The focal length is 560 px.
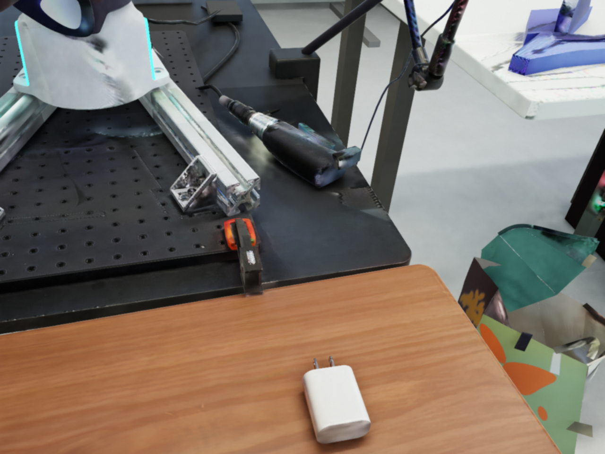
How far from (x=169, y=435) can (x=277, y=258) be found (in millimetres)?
222

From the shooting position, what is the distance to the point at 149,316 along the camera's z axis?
47.7cm

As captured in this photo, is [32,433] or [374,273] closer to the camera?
[32,433]

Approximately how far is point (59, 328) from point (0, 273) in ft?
0.344

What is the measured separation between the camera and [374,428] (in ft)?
1.346

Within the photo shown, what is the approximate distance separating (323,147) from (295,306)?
261 millimetres

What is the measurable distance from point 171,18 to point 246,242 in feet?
2.428

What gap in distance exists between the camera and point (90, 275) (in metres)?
0.527

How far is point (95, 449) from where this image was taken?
1.255ft

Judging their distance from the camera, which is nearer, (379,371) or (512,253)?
(379,371)

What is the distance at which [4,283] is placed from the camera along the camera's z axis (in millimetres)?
504

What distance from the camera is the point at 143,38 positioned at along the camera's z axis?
26.72 inches

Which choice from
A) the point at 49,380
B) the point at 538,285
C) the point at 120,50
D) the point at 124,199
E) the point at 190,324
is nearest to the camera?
the point at 49,380

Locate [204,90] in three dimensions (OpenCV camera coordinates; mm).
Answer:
(-144, -201, 831)

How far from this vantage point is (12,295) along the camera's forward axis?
509mm

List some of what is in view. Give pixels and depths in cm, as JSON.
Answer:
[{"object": "blue stand", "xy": [541, 38], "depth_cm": 84.6}, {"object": "white charger", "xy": [337, 387], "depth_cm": 40.7}]

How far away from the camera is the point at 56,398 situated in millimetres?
410

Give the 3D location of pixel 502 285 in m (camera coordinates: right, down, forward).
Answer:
(0.377, 0.110, 1.064)
